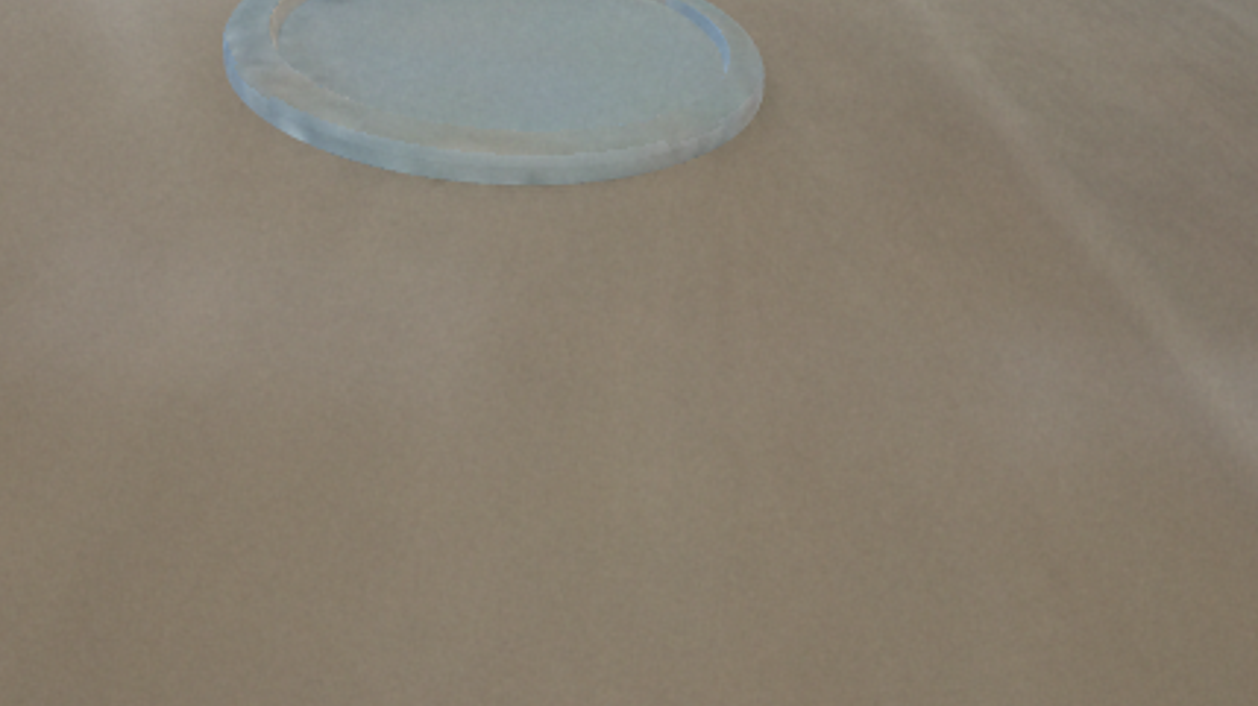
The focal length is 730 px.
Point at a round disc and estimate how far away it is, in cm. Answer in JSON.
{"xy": [558, 83], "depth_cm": 9.8}
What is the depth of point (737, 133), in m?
0.10
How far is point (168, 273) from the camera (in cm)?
6.3
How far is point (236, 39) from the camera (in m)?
0.09
